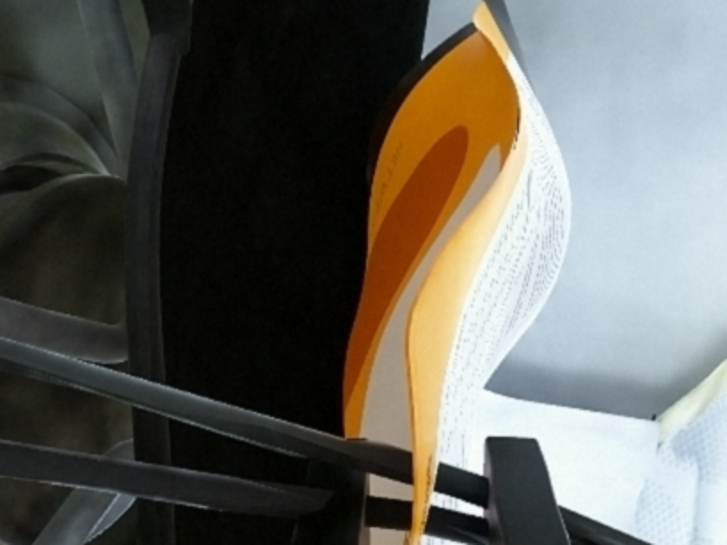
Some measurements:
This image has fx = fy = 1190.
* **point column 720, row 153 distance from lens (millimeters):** 416
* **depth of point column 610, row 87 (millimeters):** 416
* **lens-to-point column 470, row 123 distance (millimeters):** 233
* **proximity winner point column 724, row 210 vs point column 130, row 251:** point column 130, row 251
